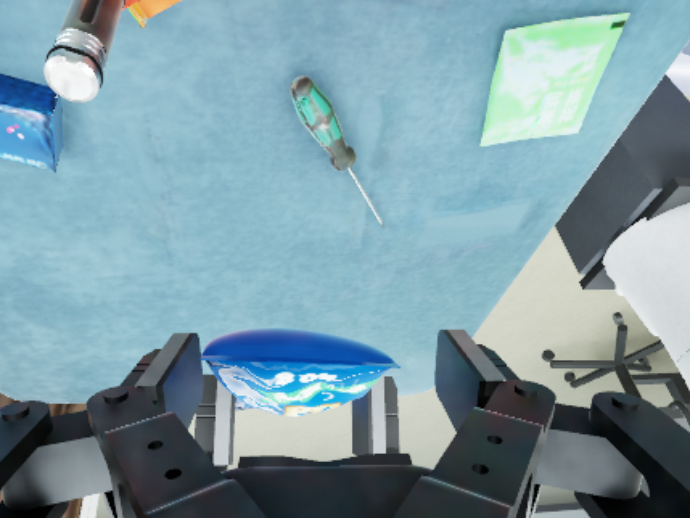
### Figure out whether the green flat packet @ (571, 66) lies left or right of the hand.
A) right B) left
A

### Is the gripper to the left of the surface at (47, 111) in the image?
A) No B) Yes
A

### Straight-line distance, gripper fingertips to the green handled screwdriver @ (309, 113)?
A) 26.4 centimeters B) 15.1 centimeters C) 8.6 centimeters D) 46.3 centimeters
A

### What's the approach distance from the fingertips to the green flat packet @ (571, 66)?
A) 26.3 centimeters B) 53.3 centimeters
A

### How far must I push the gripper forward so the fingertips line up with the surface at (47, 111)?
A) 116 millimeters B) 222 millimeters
B

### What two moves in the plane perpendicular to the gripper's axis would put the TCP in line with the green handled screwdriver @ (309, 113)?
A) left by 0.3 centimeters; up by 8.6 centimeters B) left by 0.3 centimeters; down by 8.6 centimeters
A

